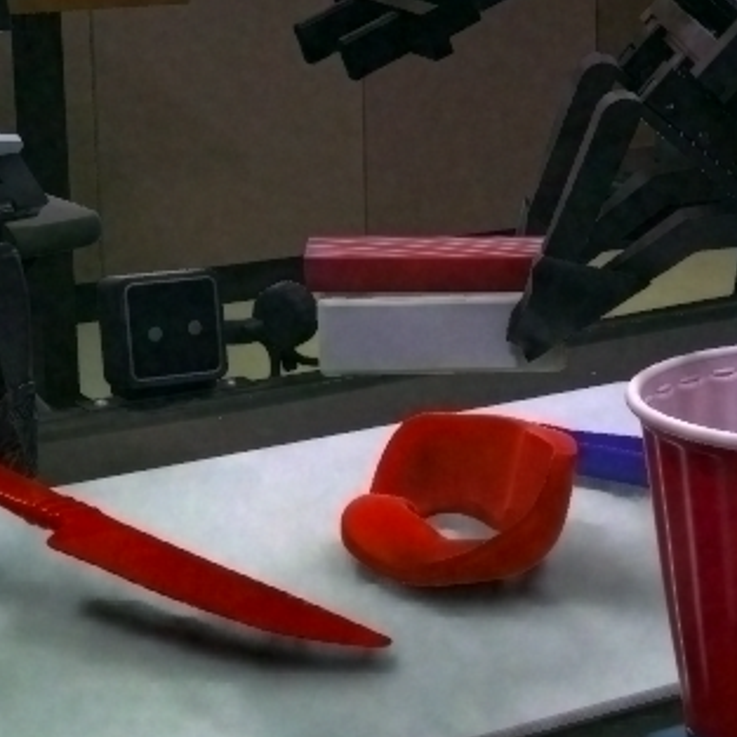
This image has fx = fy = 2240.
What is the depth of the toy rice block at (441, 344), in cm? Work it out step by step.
True size ~ 2.3 cm
Edges: (441, 292), (441, 373)
Size in the image = 373 - 292 = 81 px
Distance = focal length * true size / size in the image = 2240 * 2.3 / 81 = 63.6 cm
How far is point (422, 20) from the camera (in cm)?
116.3
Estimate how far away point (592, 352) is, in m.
1.036
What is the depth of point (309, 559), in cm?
74.3
